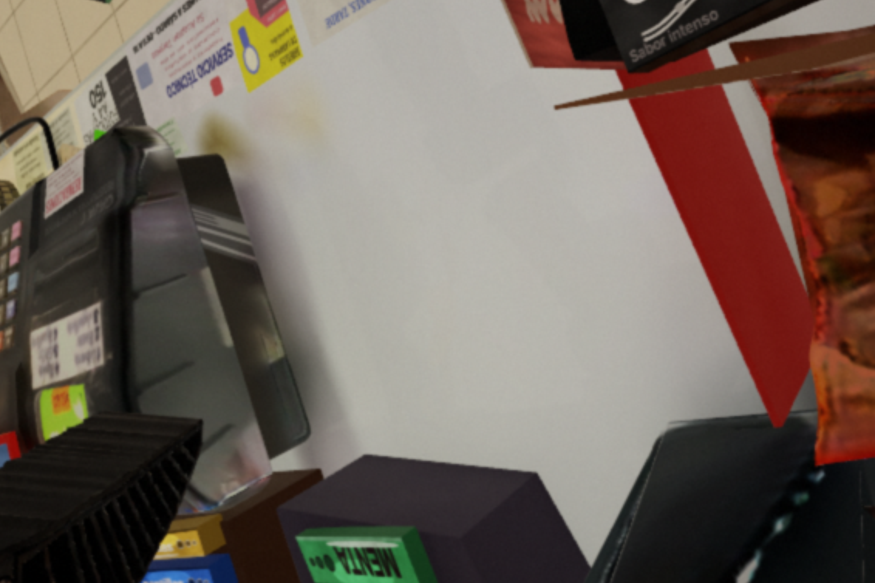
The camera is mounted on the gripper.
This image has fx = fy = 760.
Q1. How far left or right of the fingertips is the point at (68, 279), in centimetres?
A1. For the point at (68, 279): 17.4 centimetres to the left.

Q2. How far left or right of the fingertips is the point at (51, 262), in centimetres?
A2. For the point at (51, 262): 19.8 centimetres to the left.

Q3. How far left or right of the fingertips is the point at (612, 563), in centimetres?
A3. For the point at (612, 563): 11.0 centimetres to the right.

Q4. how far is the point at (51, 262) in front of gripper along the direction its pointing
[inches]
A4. That'd be 8.2 inches.

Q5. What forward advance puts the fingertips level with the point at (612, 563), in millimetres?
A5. About 99 millimetres.

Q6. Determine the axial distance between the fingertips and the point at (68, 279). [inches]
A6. Looks like 7.5 inches.

